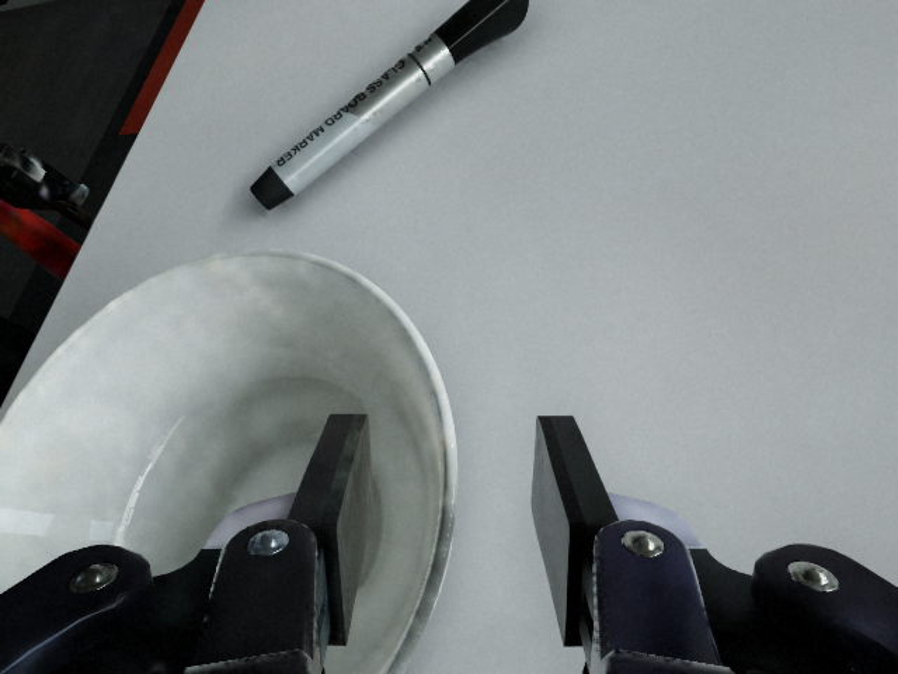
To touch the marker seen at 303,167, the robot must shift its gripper 2.3 inches to the left, 2.0 inches up and 5.5 inches forward.
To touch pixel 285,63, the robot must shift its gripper 3.2 inches to the left, 3.8 inches up and 8.4 inches forward.
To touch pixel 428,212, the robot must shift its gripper 0.3 inches to the left, 1.4 inches up and 4.8 inches forward.
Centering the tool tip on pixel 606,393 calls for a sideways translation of 1.8 inches to the right.
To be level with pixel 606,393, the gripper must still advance 2.2 inches.
